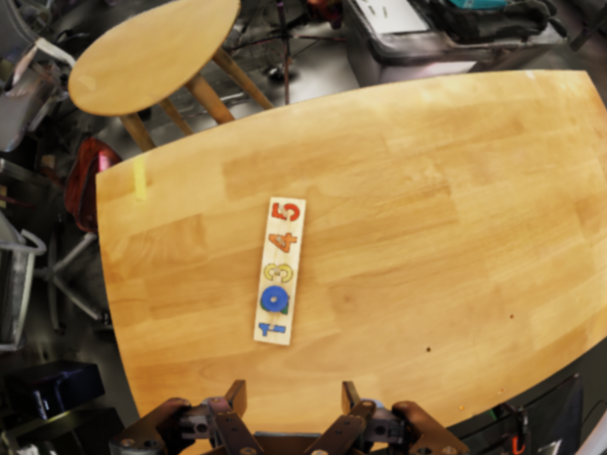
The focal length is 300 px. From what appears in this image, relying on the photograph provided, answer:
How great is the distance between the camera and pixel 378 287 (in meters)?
0.426

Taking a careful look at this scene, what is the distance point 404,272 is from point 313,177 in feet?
0.651

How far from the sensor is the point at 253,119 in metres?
0.484

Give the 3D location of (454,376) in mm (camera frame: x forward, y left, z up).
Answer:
(393, -239, -235)

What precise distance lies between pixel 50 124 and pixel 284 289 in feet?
6.085

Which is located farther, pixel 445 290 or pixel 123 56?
pixel 123 56

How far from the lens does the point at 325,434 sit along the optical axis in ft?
0.326

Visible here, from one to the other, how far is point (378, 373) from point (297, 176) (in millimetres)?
327

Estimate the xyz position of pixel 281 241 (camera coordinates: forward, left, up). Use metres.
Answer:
(0.404, 0.030, -0.019)

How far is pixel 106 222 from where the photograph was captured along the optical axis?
18.86 inches

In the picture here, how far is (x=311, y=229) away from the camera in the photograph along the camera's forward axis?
0.447 meters

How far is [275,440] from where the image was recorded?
10.3 centimetres

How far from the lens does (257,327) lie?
0.419 m

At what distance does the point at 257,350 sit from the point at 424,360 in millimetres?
256

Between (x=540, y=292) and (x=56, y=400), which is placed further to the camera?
(x=56, y=400)

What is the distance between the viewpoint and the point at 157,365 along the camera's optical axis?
0.432 m

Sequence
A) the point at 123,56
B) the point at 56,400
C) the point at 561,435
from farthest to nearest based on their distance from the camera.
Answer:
the point at 56,400 → the point at 123,56 → the point at 561,435
